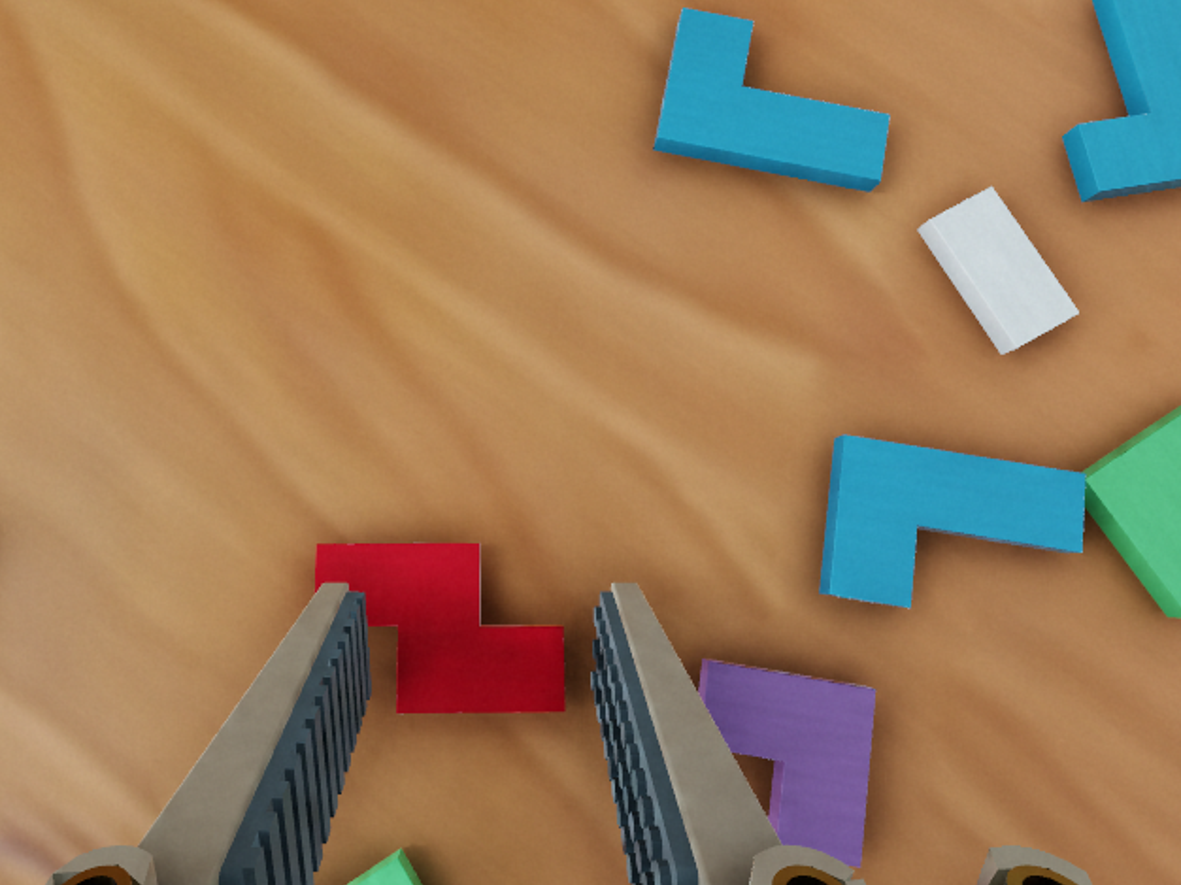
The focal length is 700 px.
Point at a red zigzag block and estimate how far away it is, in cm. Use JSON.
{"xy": [432, 599], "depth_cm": 12.6}
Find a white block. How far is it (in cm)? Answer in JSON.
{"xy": [983, 280], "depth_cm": 13.5}
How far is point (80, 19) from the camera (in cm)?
14.9
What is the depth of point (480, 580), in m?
0.13
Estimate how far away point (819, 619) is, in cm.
13.1
